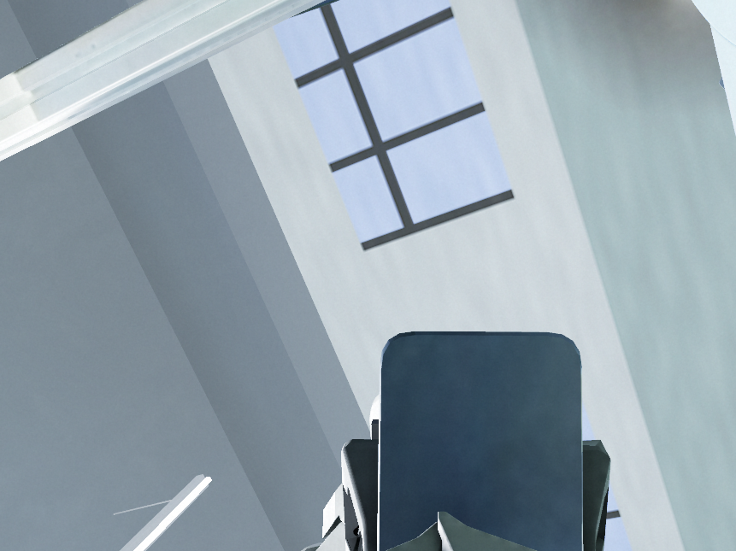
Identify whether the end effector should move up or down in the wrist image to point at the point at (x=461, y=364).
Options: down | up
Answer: up
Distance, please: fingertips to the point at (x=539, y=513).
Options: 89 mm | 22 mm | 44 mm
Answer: 44 mm
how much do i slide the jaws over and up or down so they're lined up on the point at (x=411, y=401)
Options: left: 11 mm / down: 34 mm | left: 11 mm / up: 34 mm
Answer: left: 11 mm / up: 34 mm
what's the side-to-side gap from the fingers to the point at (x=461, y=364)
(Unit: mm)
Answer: right: 7 mm
